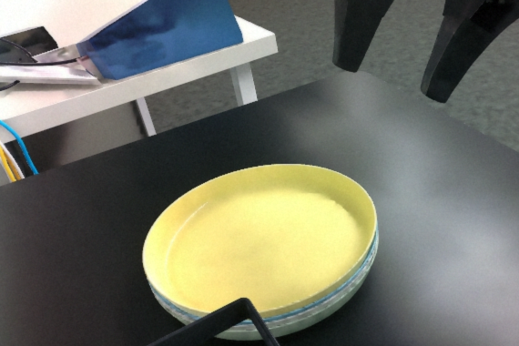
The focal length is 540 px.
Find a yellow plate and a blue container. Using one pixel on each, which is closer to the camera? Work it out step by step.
Yellow plate: at (237, 230), depth ≈ 45.4 cm
Blue container: at (111, 45), depth ≈ 80.4 cm
Compare the depths: 45.4 < 80.4
Closer to the camera: yellow plate
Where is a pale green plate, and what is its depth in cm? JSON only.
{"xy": [322, 312], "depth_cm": 36.9}
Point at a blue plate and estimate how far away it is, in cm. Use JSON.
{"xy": [297, 310], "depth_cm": 35.6}
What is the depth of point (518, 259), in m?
0.416
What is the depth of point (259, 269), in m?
0.411
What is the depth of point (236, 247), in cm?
43.6
